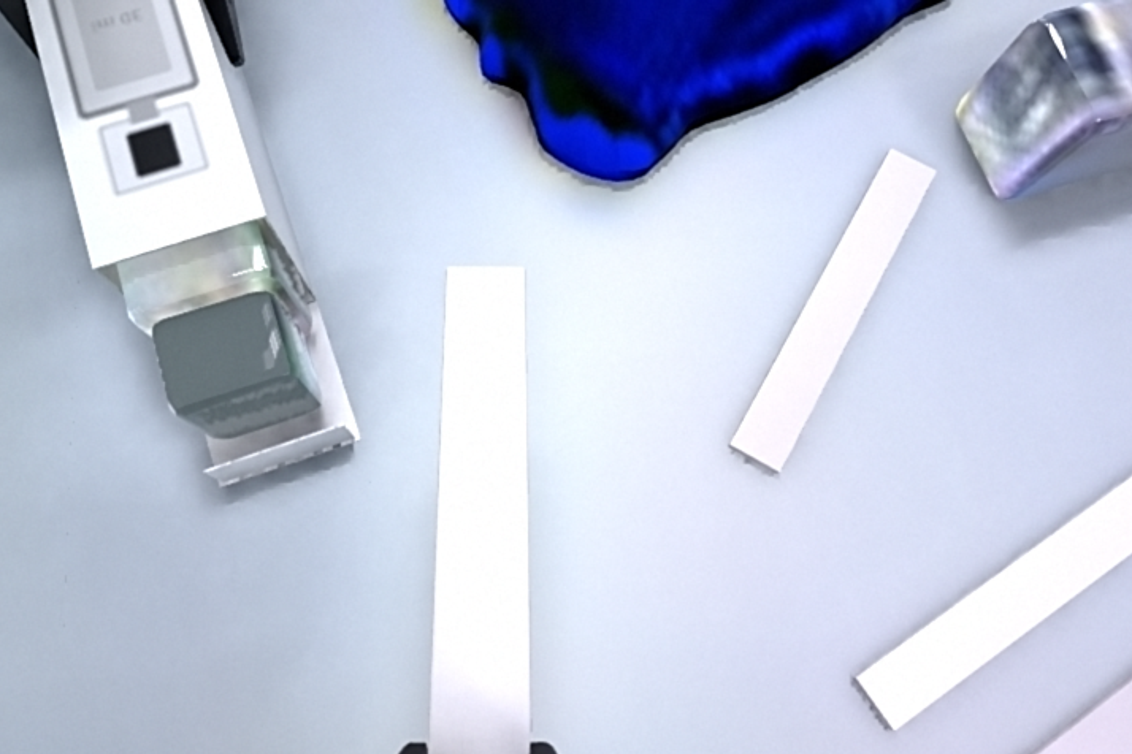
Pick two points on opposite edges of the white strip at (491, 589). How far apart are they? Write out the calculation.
Actual size: about 1.6 cm
Endpoints: (434, 588), (529, 590)
Apparent size = sqrt((529 - 434)^2 + (590 - 588)^2) = 95 px
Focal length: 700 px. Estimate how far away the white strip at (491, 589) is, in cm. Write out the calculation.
Depth = focal length * actual size / apparent size = 700 * 1.6 / 95 = 11.8 cm
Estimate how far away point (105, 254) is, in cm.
16.1
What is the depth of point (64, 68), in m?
0.172
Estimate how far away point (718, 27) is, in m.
0.203
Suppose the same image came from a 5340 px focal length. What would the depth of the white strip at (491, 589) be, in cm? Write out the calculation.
Depth = focal length * actual size / apparent size = 5340 * 1.6 / 95 = 89.9 cm
